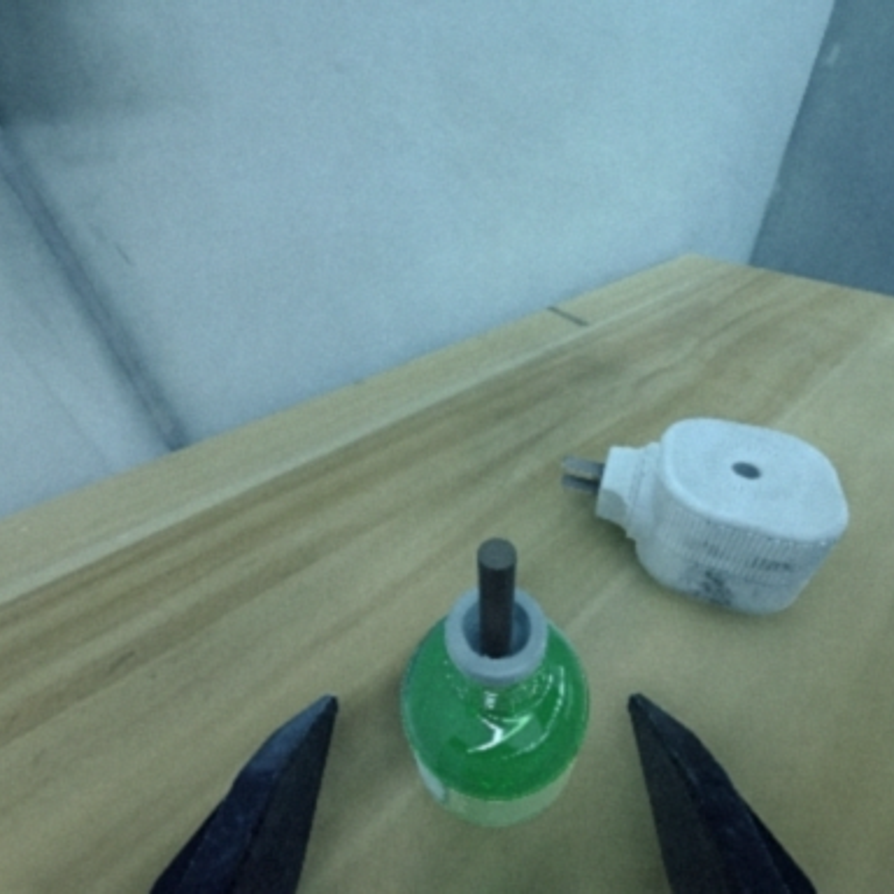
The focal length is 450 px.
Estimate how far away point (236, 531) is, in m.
0.181
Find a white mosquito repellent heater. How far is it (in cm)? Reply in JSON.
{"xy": [704, 478], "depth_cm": 14.2}
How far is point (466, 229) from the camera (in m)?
0.297
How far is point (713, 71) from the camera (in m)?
0.397
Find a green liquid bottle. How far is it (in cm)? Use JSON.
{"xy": [527, 708], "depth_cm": 9.5}
